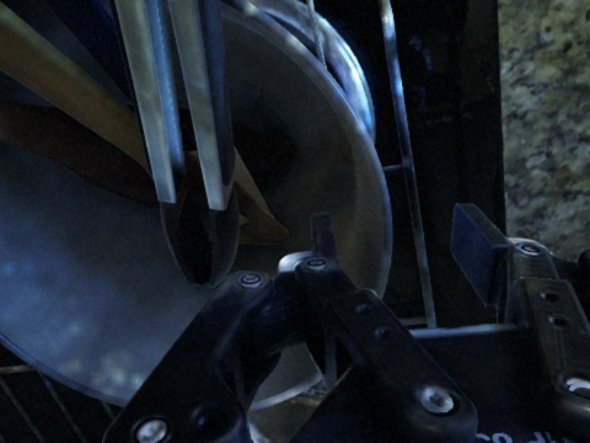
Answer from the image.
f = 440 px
[request] Could you work out the distance between the spot at (419, 244) and the metal wire rack located at (419, 243) (meters)?
[reply] 0.001 metres
[request] Less than 0.5 metres between the lens and the metal wire rack located at (419, 243)?
(A) No
(B) Yes
[reply] (B) Yes
[request] Next, the distance between the spot at (419, 12) and the spot at (186, 153).
(A) 0.337 metres
(B) 0.161 metres
[reply] (B) 0.161 metres
[request] Where along the depth axis is the spot at (436, 211), counting from the camera?
(A) 0.661 metres
(B) 0.308 metres
(C) 1.416 metres
[reply] (B) 0.308 metres
[request] Which sits closer to the camera, the spot at (419, 12) or the spot at (16, 132), in this frame?
(A) the spot at (419, 12)
(B) the spot at (16, 132)
[reply] (B) the spot at (16, 132)
[request] So how far away from us is the spot at (419, 244) in this picture?
(A) 0.301 metres
(B) 0.518 metres
[reply] (A) 0.301 metres
